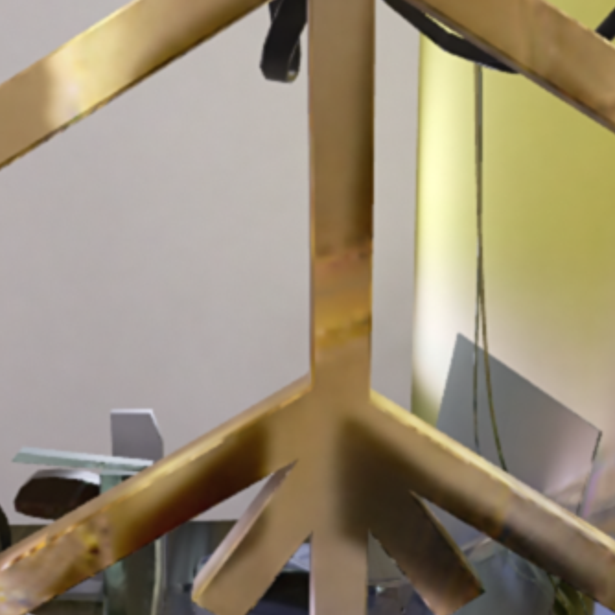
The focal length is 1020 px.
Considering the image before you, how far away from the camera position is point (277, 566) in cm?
9.8

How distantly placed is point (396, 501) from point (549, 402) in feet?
5.970

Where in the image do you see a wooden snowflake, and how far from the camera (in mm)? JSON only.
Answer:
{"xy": [336, 450], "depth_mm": 95}

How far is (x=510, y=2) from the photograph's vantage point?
0.285ft

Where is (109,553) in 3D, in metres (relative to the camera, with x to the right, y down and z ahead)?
(-0.019, 0.024, 0.096)

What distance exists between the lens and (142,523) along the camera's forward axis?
9.6 cm

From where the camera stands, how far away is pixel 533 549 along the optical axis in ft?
0.323

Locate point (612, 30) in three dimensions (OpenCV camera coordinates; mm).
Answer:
(78, -70, 269)

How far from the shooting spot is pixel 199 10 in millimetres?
86

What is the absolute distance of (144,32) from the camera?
86mm

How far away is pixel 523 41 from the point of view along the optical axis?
88 mm

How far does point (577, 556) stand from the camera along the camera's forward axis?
99mm
